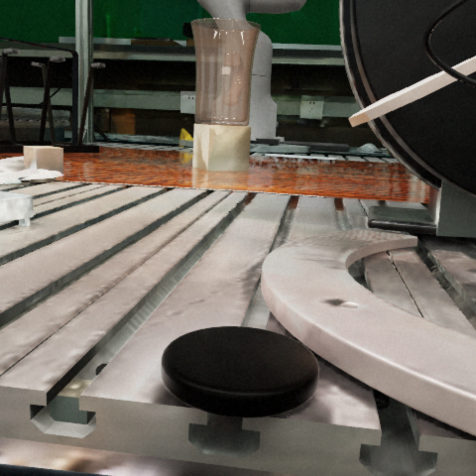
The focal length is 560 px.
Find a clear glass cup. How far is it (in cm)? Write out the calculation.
Pixel: (224, 98)
Endpoints: (225, 19), (225, 125)
Apparent span = 125 - 19 = 106 px
True span ≈ 12.9 cm
Distance from the camera = focal length * true span / apparent span = 560 * 12.9 / 106 = 68.2 cm
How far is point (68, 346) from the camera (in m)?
0.163
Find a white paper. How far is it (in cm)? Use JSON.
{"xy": [15, 166], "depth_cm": 58.7}
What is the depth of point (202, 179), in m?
0.621
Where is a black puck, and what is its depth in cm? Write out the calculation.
Pixel: (200, 366)
Endpoints: (160, 372), (319, 372)
Apparent span = 319 - 160 = 159 px
True span ≈ 3.9 cm
Distance from the camera = focal length * true span / apparent span = 560 * 3.9 / 159 = 13.7 cm
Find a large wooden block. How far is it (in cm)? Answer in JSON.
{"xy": [209, 145], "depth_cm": 72.2}
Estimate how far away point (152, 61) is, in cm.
226.0
